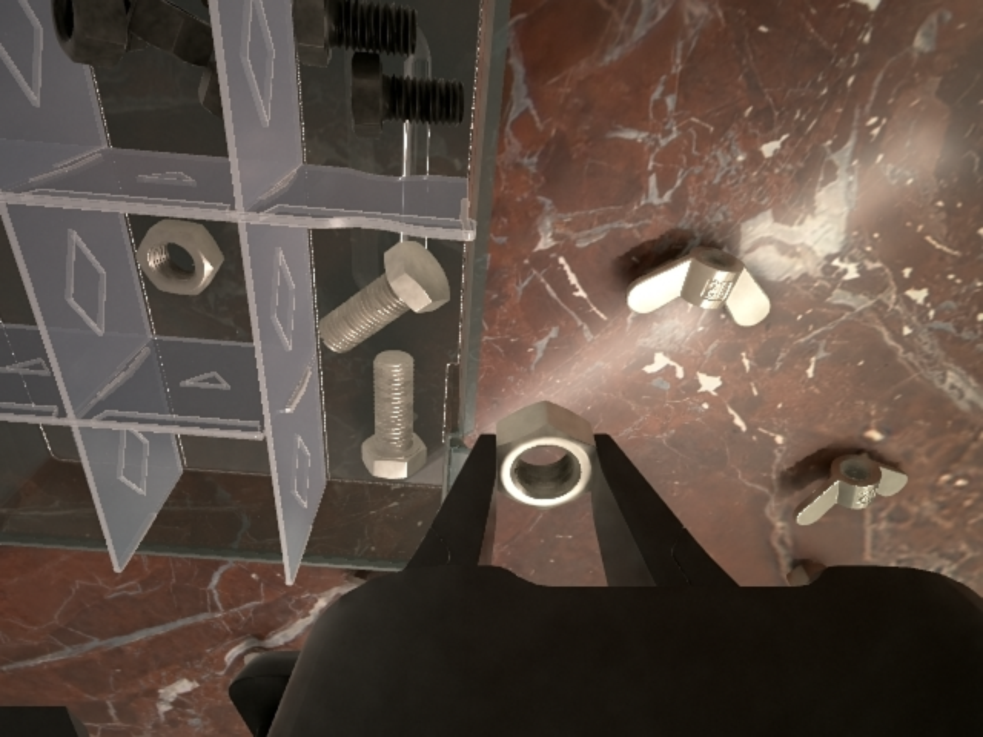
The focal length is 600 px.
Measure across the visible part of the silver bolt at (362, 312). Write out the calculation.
Physical size ≈ 5.2 cm
Edge pixels: (322, 339), (437, 262)
Size in the image = √((437 - 322)² + (339 - 262)²) = 138 px
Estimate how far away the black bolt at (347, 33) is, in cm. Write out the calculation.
Physical size ≈ 3.3 cm
Edge pixels: (294, 33), (416, 33)
Size in the image = 416 - 294 = 122 px
Depth = focal length × physical size / size in the image = 600 × 3.3 / 122 = 16.2 cm
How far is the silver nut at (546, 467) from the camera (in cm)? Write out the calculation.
Physical size ≈ 2.7 cm
Edge pixels: (546, 401), (546, 509)
Size in the image = 509 - 401 = 108 px
Depth = focal length × physical size / size in the image = 600 × 2.7 / 108 = 15.0 cm
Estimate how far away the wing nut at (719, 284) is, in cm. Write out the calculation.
Physical size ≈ 4.5 cm
Edge pixels: (642, 276), (762, 290)
Size in the image = √((762 - 642)² + (290 - 276)²) = 121 px
Depth = focal length × physical size / size in the image = 600 × 4.5 / 121 = 22.3 cm
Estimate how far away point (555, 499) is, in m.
0.146
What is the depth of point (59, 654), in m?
0.356
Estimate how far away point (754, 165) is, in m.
0.204
